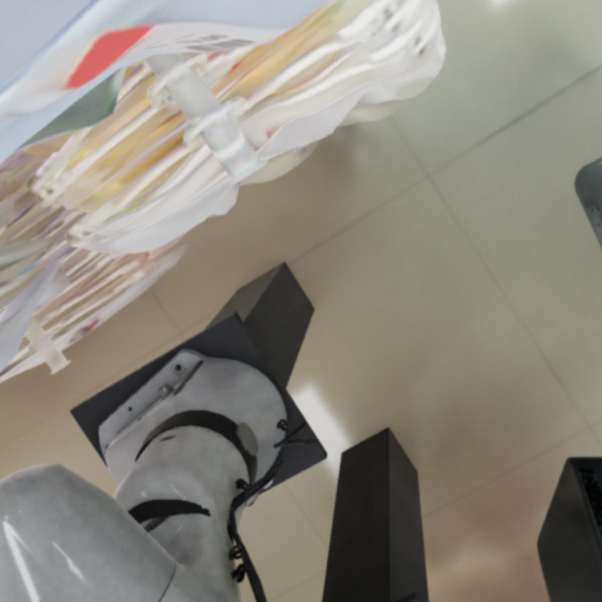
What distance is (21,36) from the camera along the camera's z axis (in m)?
0.23

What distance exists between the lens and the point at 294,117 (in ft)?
1.52

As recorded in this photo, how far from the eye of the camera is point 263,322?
1077 millimetres

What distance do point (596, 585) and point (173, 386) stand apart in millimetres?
761

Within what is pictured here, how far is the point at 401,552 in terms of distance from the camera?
110.7 cm

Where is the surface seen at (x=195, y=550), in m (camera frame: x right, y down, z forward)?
(-0.080, 0.188, 0.561)

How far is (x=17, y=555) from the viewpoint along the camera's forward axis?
0.45m

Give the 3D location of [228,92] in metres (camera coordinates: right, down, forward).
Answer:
(-0.049, -0.142, 0.461)

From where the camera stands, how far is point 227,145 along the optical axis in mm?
382

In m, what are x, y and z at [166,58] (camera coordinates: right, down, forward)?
(-0.074, -0.134, 0.373)

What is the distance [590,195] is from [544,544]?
1132 mm

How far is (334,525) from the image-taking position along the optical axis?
122.9 cm

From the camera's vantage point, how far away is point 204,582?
52.8 centimetres

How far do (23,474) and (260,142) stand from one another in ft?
0.90

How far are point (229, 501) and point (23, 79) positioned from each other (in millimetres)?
522

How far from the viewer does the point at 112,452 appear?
78.1 centimetres

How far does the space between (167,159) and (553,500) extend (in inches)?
15.49
